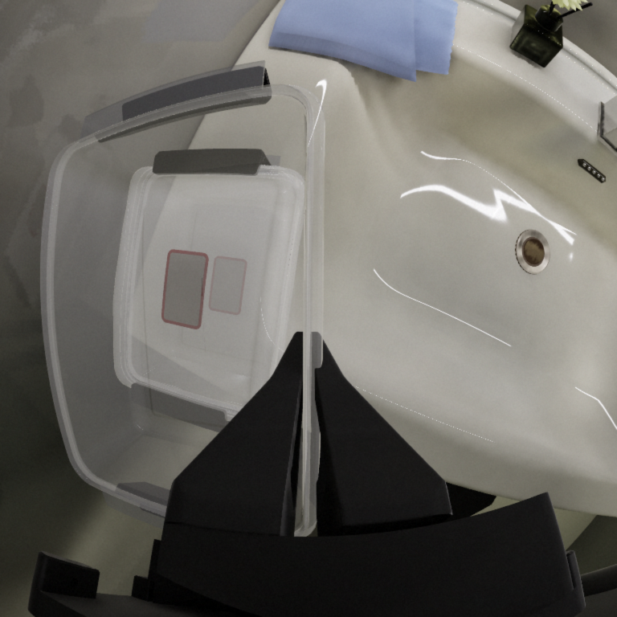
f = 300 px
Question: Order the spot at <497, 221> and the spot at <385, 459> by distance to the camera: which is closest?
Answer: The spot at <385, 459>.

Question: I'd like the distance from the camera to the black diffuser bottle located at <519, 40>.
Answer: 15.4 cm.

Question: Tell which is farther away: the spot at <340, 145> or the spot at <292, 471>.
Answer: The spot at <340, 145>.

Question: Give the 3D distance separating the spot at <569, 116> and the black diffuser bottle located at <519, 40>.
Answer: 9.0 cm.

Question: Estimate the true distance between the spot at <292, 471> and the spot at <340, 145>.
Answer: 26.2 cm.

